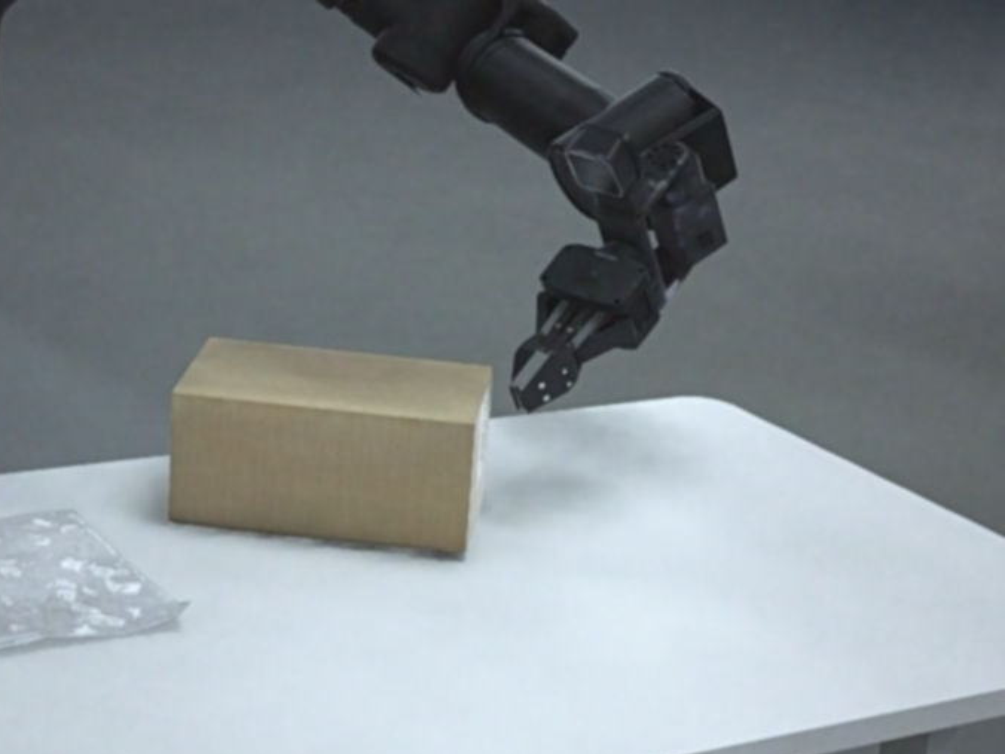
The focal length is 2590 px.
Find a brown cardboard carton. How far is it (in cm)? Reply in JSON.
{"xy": [393, 481], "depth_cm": 187.6}
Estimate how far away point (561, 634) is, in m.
1.781
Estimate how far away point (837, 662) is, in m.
1.779
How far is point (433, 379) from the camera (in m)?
1.942
